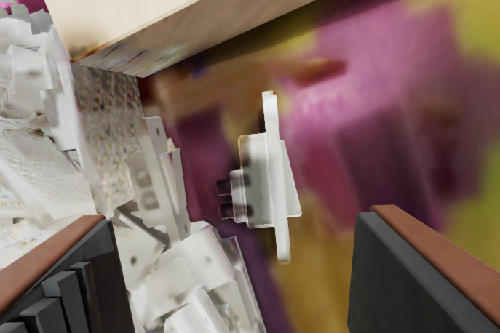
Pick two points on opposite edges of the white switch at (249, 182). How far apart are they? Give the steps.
True size: about 2.7 cm
Edge pixels: (216, 190), (292, 174)
Apparent size = sqrt((292 - 216)^2 + (190 - 174)^2) = 78 px
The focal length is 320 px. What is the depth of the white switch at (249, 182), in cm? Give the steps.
Depth = focal length * true size / apparent size = 320 * 2.7 / 78 = 11.1 cm
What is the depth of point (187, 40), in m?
0.106
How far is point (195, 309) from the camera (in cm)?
13.2
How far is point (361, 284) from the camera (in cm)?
5.7
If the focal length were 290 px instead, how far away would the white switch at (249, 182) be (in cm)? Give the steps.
Depth = focal length * true size / apparent size = 290 * 2.7 / 78 = 10.0 cm
